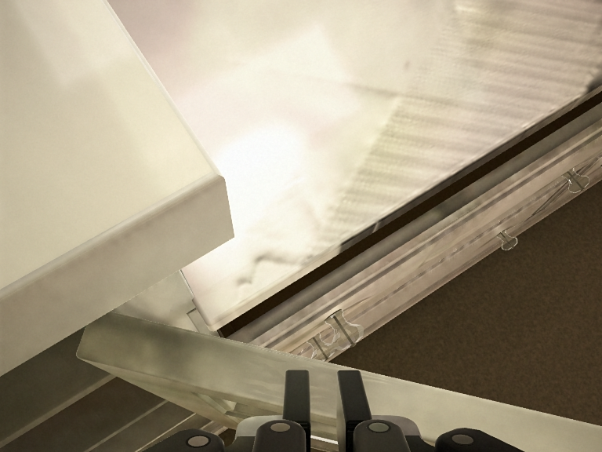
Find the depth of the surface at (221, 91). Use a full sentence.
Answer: The surface at (221, 91) lies at roughly 45.4 cm from the camera.
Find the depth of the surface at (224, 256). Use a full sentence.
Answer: The surface at (224, 256) lies at roughly 40.8 cm from the camera.
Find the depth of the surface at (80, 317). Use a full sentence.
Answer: The surface at (80, 317) lies at roughly 22.9 cm from the camera.
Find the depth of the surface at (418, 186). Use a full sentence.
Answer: The surface at (418, 186) lies at roughly 43.2 cm from the camera.
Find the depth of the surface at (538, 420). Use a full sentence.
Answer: The surface at (538, 420) lies at roughly 27.7 cm from the camera.
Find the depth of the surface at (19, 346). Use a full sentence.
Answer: The surface at (19, 346) lies at roughly 21.8 cm from the camera.
